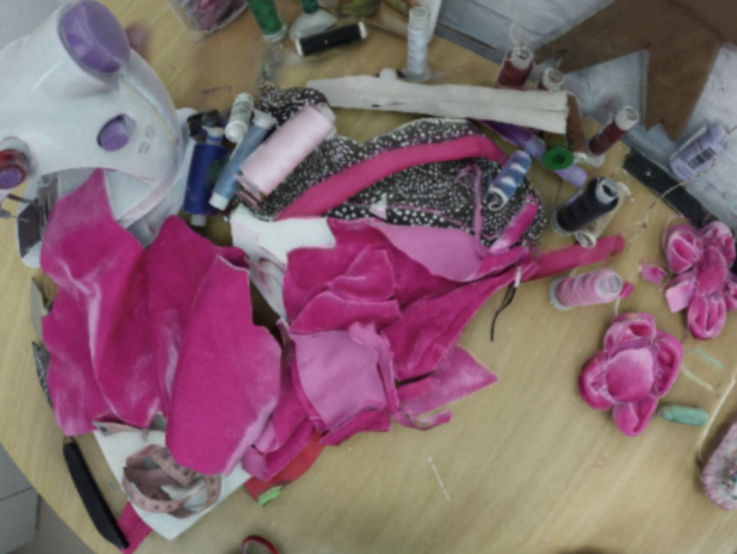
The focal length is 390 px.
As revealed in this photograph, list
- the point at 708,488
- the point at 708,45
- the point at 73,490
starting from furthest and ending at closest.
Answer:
the point at 73,490 → the point at 708,488 → the point at 708,45

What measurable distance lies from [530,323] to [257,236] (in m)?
0.18

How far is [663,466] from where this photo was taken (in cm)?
20.6

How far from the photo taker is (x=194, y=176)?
0.23 m

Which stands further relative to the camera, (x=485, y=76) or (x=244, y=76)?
(x=244, y=76)

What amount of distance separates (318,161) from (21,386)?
14.67 inches

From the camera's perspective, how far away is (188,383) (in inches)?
7.91

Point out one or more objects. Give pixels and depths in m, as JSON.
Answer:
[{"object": "pale pink pincushion", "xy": [727, 457], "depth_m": 0.180}, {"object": "pink measuring tape", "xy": [157, 504], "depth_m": 0.200}, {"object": "pink fabric flower", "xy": [695, 292], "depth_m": 0.210}]

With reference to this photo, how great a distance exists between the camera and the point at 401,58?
26.3cm

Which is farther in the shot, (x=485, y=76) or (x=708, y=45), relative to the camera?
(x=485, y=76)

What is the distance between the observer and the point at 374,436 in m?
0.23

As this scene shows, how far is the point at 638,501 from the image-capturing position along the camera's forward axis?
205mm

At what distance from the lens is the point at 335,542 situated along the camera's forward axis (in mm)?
227

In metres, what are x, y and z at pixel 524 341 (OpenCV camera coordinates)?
(0.100, 0.041, 0.230)

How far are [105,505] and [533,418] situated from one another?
360 mm

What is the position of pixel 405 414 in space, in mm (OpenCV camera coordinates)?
(22, 87, 233)

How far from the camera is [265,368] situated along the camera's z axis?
208 millimetres

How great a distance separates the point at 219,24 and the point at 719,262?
45.5cm
